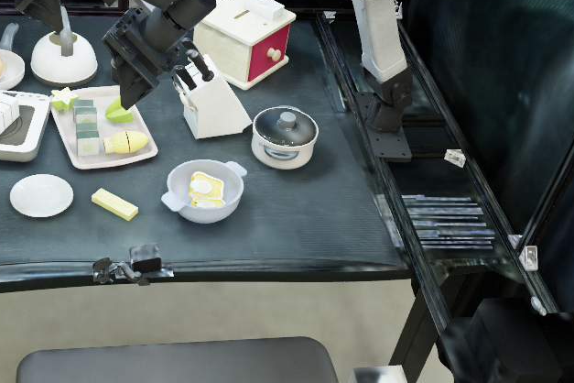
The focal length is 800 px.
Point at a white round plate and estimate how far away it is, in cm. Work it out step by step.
Position in the image: (37, 203)
Endpoints: (10, 195), (73, 195)
Span in the image = 73 - 10 = 63 px
Physical span ≈ 9.9 cm
Depth = focal length × physical span / span in the image = 800 × 9.9 / 63 = 125.7 cm
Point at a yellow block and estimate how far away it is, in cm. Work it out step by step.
Position in the image: (102, 198)
Endpoints: (94, 193), (135, 215)
Span in the image = √((135 - 94)² + (215 - 193)²) = 47 px
Physical span ≈ 7.8 cm
Depth = focal length × physical span / span in the image = 800 × 7.8 / 47 = 132.8 cm
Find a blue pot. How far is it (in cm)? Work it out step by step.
Position in the image: (180, 192)
Endpoints: (168, 177), (239, 200)
Span in the image = √((239 - 168)² + (200 - 177)²) = 75 px
Physical span ≈ 12.1 cm
Depth = focal length × physical span / span in the image = 800 × 12.1 / 75 = 129.1 cm
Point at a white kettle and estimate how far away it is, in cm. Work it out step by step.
Position in the image: (61, 53)
Endpoints: (33, 73), (84, 37)
Span in the image = √((84 - 33)² + (73 - 37)²) = 62 px
Physical span ≈ 11.8 cm
Depth = focal length × physical span / span in the image = 800 × 11.8 / 62 = 152.3 cm
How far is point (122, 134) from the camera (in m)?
1.367
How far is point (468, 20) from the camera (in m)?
1.569
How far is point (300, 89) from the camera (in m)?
1.583
